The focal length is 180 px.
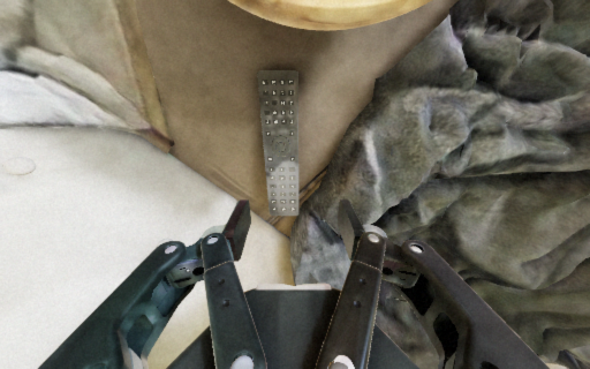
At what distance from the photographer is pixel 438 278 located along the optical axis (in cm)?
7.1

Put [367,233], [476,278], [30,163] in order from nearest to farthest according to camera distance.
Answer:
[367,233]
[30,163]
[476,278]

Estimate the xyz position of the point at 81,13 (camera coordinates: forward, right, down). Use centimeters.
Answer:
(17.6, -21.1, -16.9)

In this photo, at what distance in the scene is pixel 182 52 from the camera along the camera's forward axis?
20.4cm

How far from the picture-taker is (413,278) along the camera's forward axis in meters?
0.09

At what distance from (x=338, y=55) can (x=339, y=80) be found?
24 millimetres

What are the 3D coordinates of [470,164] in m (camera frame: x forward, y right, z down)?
(0.176, 0.174, -0.020)

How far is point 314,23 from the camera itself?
97 mm

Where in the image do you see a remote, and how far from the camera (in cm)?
(275, 85), 19.3 cm

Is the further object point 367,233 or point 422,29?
point 422,29

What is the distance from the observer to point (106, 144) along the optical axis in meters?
0.22

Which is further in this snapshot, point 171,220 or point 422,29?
point 171,220

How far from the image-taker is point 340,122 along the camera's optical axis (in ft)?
0.78

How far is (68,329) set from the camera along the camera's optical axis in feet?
0.49

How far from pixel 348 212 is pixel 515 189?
21.1 cm

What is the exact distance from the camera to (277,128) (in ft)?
0.70

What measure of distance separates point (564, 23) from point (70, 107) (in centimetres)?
48.5

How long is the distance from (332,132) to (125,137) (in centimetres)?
27.8
